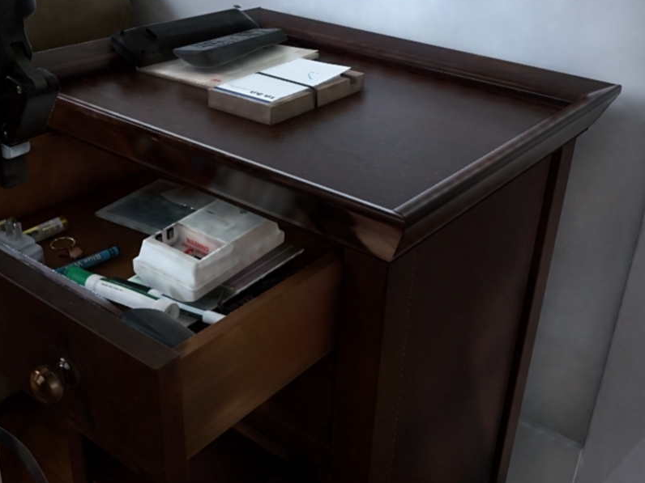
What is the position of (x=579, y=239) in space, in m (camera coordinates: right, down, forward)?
(0.311, -0.003, 0.936)

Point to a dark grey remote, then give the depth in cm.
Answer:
(238, 42), 88.0 cm

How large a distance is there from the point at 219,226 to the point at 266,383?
0.167 m

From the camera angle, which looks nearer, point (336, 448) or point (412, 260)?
point (412, 260)

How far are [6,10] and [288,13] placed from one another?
63.0cm

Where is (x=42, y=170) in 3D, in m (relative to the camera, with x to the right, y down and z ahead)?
(-0.282, -0.072, 0.780)

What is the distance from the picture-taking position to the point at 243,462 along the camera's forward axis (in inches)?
41.45

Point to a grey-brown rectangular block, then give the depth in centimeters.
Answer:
(344, 87), 81.6 centimeters

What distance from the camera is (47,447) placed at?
126.4cm

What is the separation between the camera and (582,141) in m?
0.891

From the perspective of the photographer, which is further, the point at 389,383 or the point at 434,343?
the point at 434,343

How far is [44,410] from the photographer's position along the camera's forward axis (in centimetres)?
134.2

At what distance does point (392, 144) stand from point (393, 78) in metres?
0.214

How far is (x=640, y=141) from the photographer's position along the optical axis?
850mm

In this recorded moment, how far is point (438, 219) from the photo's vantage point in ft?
1.867

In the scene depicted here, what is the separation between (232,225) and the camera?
0.673 meters

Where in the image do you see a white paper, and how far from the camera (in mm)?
(263, 86), 768 mm

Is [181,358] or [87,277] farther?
[87,277]

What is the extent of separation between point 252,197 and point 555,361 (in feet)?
1.915

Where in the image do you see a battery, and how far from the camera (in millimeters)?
(55, 226), 742 millimeters

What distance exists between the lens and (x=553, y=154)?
80.3cm
